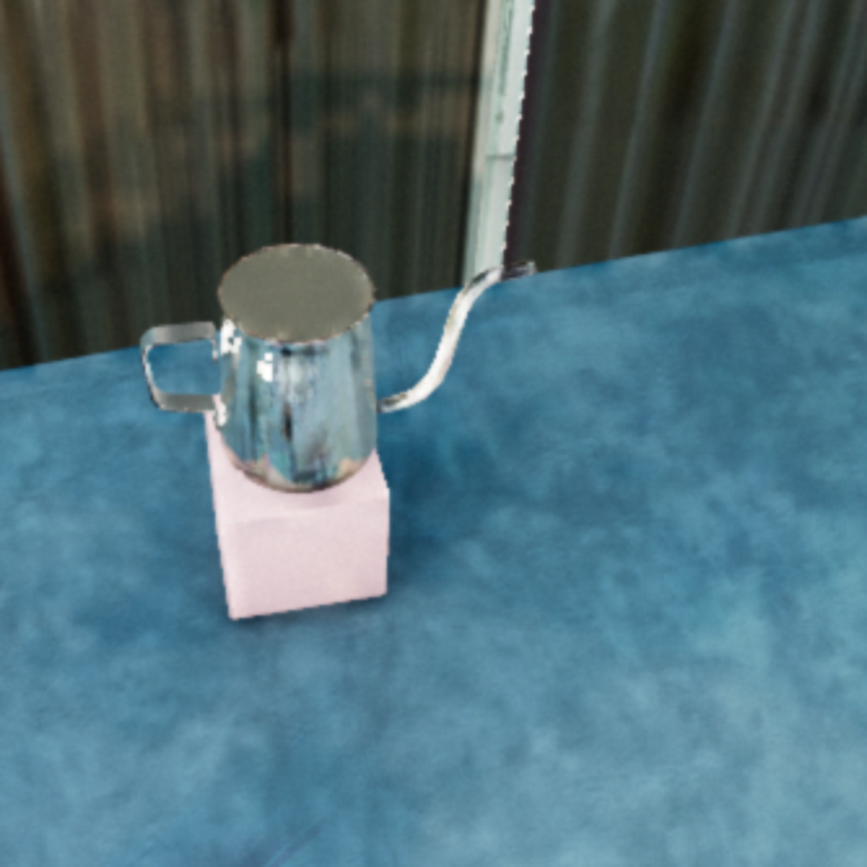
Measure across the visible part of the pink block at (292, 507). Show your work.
Physical size ≈ 7.3 cm
Endpoints: (215, 516), (389, 497)
Apparent size = √((389 - 215)² + (516 - 497)²) = 175 px
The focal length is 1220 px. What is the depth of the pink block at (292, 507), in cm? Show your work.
Distance from the camera = focal length × physical size / apparent size = 1220 × 7.3 / 175 = 50.9 cm
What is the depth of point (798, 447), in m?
0.62
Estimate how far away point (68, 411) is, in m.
0.65
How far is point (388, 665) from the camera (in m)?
0.52
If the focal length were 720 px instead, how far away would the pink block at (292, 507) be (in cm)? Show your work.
Distance from the camera = focal length × physical size / apparent size = 720 × 7.3 / 175 = 30.0 cm
